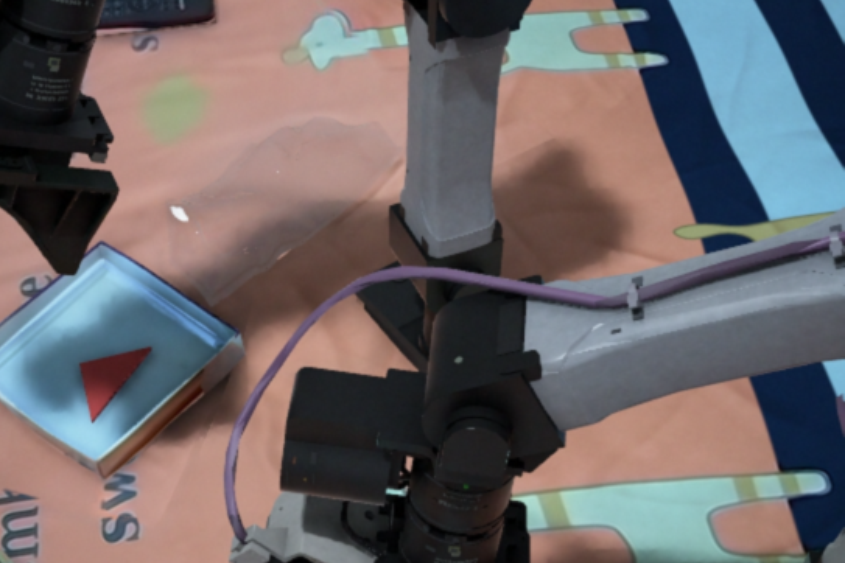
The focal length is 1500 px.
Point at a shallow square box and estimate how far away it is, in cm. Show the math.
Location: (185, 360)
Endpoints: (26, 425), (178, 290)
Size in the image = √((178 - 26)² + (425 - 290)²) = 203 px
Actual size ≈ 17.4 cm
Depth = focal length · actual size / size in the image = 1500 · 17.4 / 203 = 128.6 cm
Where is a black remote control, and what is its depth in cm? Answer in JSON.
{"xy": [176, 3], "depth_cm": 156.2}
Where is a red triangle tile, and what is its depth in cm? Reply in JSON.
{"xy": [105, 384], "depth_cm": 121.6}
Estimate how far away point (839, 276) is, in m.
0.667
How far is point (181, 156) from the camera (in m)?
1.418
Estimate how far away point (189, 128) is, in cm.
144.5
